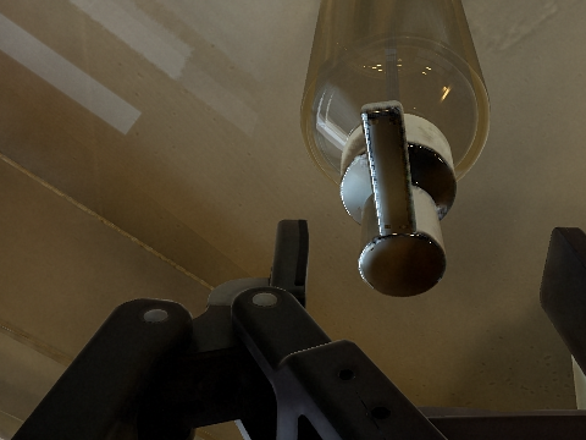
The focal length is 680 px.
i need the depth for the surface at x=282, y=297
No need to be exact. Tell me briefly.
The depth is 12 cm.

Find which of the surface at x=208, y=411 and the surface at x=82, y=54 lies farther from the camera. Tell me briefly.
It would be the surface at x=82, y=54.

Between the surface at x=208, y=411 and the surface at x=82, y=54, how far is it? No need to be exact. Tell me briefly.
My estimate is 29 cm.

